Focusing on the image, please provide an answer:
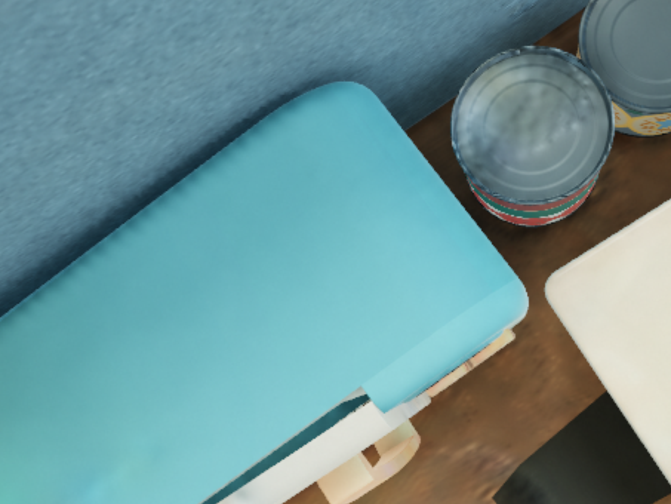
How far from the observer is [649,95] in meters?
0.39

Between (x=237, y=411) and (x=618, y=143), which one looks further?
(x=618, y=143)

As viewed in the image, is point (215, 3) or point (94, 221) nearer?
point (215, 3)

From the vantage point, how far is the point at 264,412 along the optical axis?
0.31 m

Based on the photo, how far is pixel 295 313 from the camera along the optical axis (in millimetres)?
311

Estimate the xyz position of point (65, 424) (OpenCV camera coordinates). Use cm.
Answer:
(-9.1, 5.8, 32.3)

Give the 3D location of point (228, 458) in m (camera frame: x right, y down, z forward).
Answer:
(-0.035, 0.068, 0.311)

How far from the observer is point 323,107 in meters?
0.32

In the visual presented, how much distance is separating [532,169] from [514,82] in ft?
0.12

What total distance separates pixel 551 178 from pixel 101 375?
0.18 m

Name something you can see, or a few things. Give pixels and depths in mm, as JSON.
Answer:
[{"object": "short tin can", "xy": [651, 27], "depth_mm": 390}, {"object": "teal toy", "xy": [218, 414], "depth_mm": 313}]

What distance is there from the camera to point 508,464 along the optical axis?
17.27 inches

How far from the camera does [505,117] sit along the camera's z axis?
37.4 centimetres

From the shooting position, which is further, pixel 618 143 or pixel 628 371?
pixel 618 143

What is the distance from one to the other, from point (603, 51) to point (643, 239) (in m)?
0.10

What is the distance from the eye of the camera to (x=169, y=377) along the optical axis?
31.7 centimetres

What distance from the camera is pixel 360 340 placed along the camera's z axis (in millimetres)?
307
